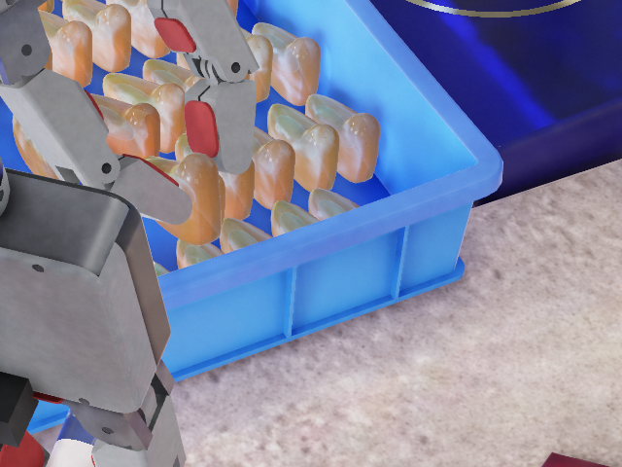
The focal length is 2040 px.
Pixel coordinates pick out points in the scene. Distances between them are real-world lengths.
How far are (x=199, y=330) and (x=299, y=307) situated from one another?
6.8 centimetres

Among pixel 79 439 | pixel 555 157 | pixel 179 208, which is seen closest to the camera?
pixel 79 439

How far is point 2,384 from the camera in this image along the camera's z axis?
2.906ft

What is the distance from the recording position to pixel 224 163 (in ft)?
3.636

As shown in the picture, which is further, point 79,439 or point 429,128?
point 429,128

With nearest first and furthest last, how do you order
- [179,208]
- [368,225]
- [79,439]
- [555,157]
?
[79,439]
[179,208]
[368,225]
[555,157]

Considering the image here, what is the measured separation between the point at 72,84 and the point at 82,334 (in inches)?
9.71

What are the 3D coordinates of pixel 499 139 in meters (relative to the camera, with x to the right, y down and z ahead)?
(0.124, -0.062, 1.342)

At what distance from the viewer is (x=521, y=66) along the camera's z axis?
1.396 metres

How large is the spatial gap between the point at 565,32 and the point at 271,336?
12.98 inches

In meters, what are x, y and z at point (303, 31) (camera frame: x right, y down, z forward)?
(-0.005, -0.141, 1.426)

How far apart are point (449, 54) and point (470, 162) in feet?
0.565

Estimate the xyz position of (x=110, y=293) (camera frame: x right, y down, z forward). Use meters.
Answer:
(-0.079, 0.024, 0.805)

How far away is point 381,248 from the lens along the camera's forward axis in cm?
124.9

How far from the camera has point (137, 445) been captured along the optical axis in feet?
2.992

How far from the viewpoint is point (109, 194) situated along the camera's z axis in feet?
2.671

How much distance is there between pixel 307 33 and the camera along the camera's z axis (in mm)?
1421

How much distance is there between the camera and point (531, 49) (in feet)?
4.623

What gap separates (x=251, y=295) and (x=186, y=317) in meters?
0.043

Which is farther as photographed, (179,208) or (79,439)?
(179,208)

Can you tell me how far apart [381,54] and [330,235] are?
0.179m

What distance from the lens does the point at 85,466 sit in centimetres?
102.3

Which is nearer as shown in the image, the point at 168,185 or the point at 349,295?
the point at 168,185
